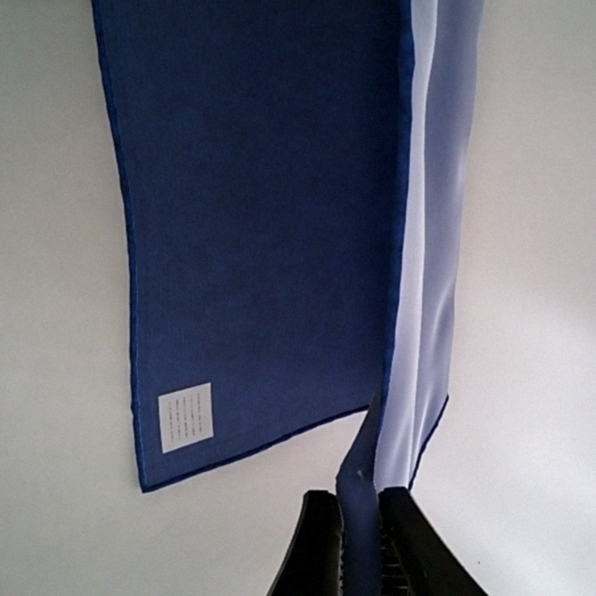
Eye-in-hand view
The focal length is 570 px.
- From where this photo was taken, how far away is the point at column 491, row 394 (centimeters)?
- 27.7 centimeters
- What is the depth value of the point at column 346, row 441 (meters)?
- 0.242 meters
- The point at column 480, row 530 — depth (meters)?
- 0.306 meters
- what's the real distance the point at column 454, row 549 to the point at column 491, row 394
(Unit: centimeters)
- 9.0 centimeters
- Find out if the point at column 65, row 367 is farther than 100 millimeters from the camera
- yes
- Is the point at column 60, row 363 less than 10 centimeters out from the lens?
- no
